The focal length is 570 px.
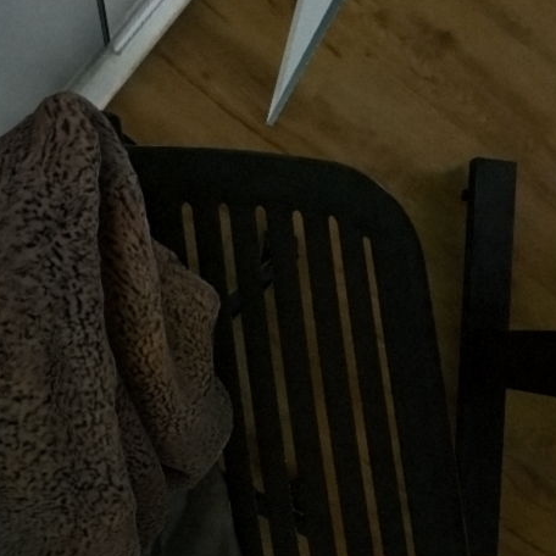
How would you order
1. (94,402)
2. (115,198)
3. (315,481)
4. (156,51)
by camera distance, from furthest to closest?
(156,51) > (315,481) > (115,198) > (94,402)

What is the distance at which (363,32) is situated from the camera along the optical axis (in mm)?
966

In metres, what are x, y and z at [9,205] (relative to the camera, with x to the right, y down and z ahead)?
(-0.108, -0.029, 0.228)

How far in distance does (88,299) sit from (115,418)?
0.049 m

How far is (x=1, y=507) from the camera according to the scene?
0.221 meters

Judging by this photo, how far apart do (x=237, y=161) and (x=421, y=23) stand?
29.30 inches

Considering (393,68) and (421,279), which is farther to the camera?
(393,68)

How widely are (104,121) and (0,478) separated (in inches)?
6.30

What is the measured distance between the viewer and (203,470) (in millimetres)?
302

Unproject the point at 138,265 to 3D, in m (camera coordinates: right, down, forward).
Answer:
(-0.064, -0.006, 0.260)

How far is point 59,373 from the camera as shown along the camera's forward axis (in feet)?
0.706

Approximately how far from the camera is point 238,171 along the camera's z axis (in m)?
0.385

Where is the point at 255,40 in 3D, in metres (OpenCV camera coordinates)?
(-0.036, -0.373, 0.925)

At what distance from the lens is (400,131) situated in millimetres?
964

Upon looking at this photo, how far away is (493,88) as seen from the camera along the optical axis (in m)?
1.007

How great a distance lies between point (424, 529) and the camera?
1.328 feet

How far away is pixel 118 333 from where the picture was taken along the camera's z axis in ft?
0.867

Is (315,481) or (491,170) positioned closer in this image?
(315,481)

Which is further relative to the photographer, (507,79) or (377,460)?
(507,79)

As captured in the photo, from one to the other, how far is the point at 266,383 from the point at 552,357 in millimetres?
443

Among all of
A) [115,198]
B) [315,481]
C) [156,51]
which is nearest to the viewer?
[115,198]

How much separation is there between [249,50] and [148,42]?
157 mm

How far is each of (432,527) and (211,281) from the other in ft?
0.785
